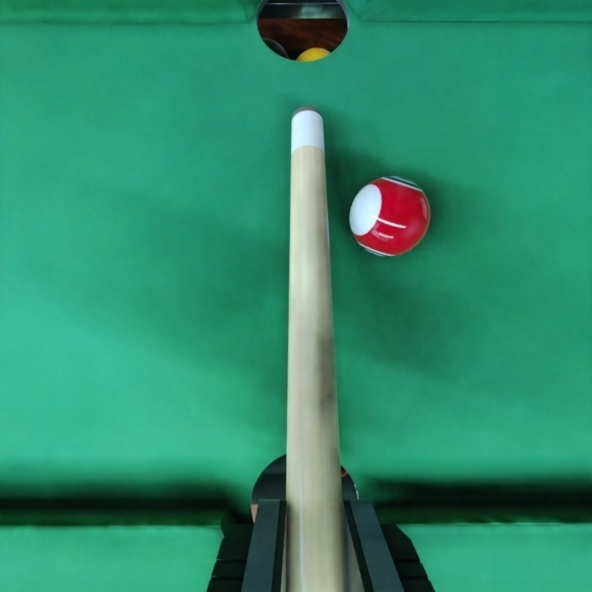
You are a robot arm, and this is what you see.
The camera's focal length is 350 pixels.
To be in line with the red pool ball located at x=393, y=210, the fingertips should slide 23 millimeters to the right.
The axial distance from the jaws to the red pool ball located at x=393, y=210 is 24 millimeters.
Aligning the fingers with the red pool ball located at x=393, y=210, as seen in the wrist camera, takes a vertical move of 83 millimeters up.
